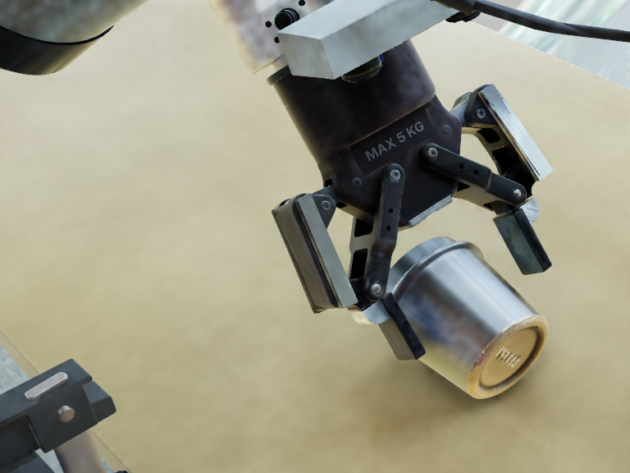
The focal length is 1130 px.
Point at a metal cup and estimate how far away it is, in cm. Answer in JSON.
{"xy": [490, 339], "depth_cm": 57.4}
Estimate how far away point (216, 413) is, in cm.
63.0
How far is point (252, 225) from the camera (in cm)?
75.7
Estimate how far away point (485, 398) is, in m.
0.615
